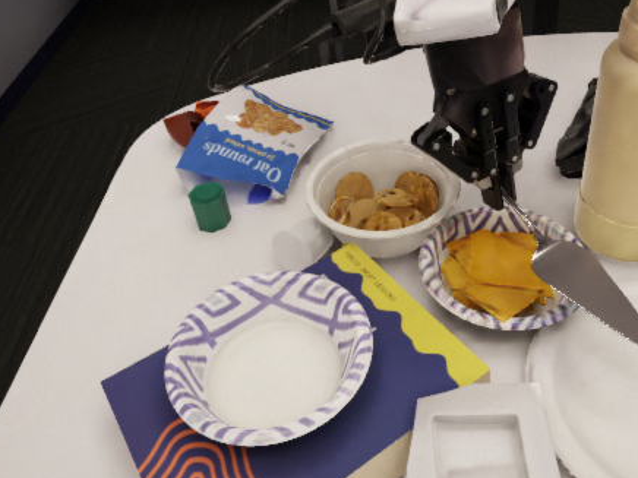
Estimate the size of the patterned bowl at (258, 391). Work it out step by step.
Real span ~ 14.9 cm
Edge pixels: (172, 405), (364, 310)
Span in pixels = sqrt((364 - 172)**2 + (405 - 310)**2) = 214 px
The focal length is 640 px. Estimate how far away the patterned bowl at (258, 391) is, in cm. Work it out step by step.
Distance from the camera = focal length * real span / span in pixels = 640 * 14.9 / 214 = 44.6 cm
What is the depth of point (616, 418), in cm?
48.4
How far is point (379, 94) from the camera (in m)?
0.897
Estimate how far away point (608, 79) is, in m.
0.527
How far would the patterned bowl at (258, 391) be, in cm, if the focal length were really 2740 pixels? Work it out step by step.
Distance from the camera = focal length * real span / span in pixels = 2740 * 14.9 / 214 = 190.8 cm
